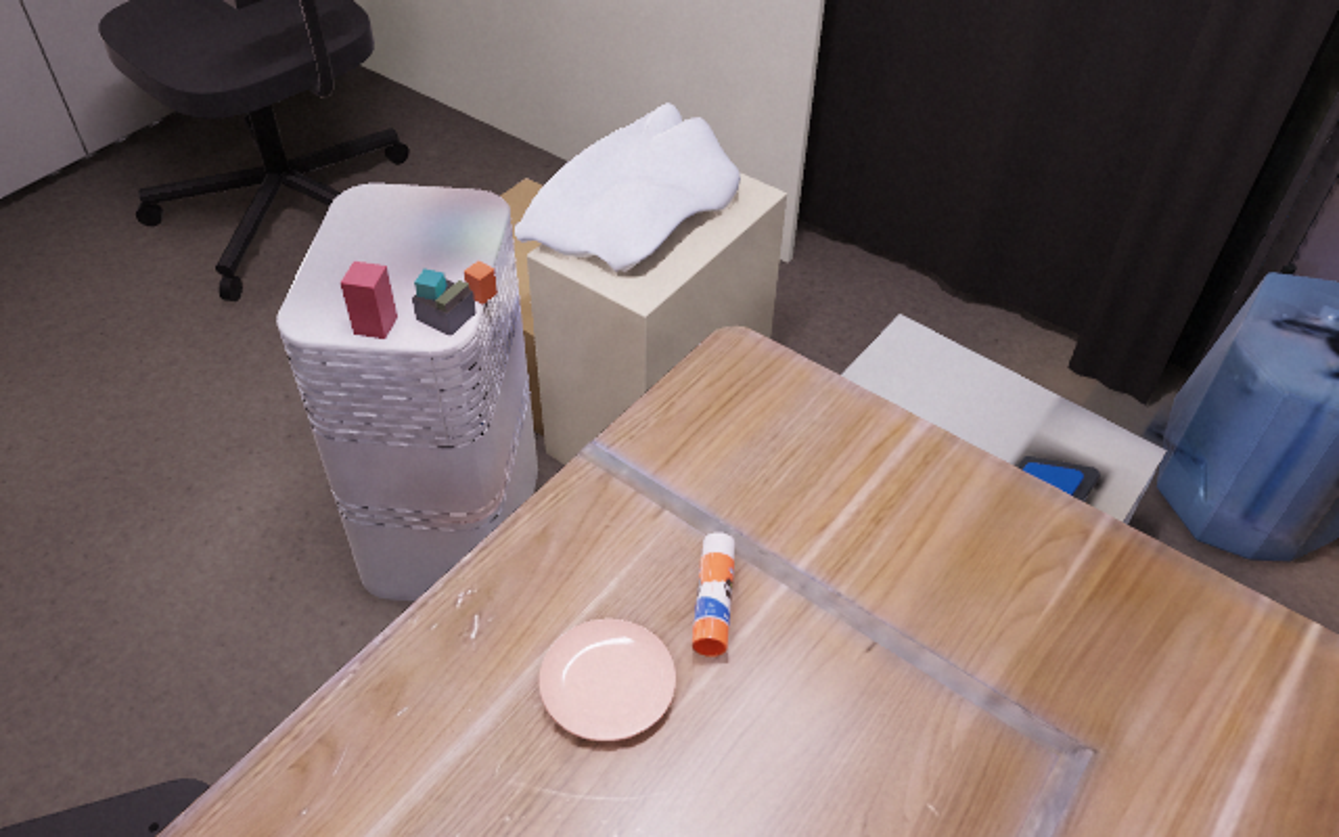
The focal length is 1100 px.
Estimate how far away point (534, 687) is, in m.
0.81
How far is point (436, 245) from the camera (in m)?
1.58
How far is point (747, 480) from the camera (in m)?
0.94
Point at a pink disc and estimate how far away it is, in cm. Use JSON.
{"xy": [639, 670], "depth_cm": 81.4}
